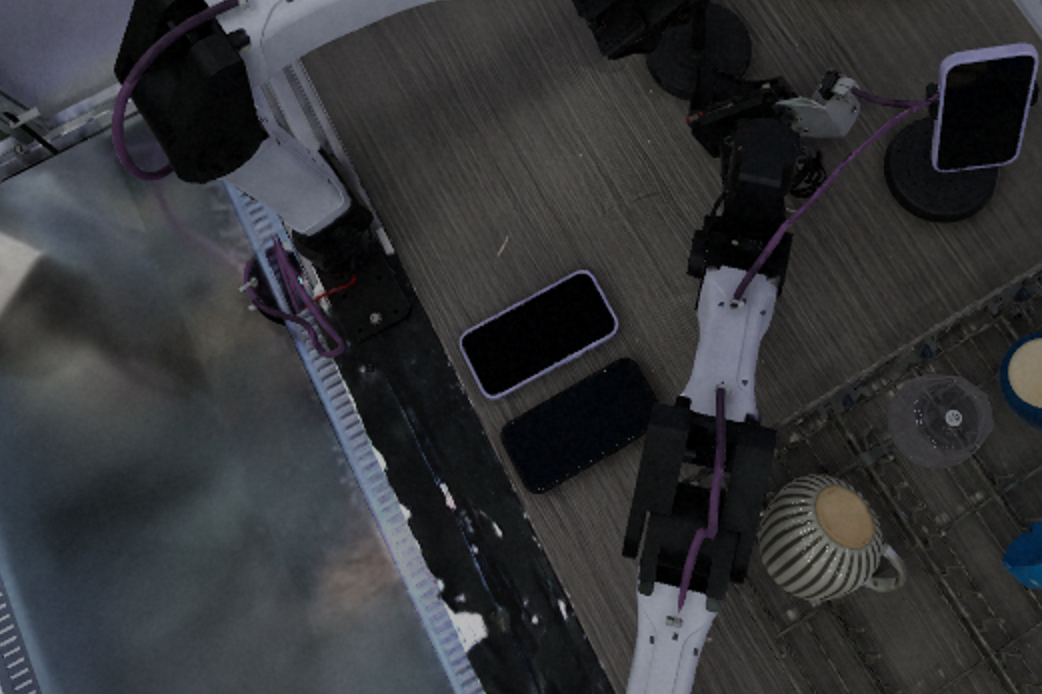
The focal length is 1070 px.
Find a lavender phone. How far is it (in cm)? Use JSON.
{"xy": [511, 349], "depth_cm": 106.0}
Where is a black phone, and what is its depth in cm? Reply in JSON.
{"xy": [603, 419], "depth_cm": 103.4}
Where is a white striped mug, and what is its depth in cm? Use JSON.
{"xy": [833, 549], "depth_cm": 86.8}
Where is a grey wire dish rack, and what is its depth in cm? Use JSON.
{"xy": [1015, 299], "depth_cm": 95.3}
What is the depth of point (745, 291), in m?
0.893
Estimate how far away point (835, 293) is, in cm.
106.8
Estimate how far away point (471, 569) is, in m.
1.016
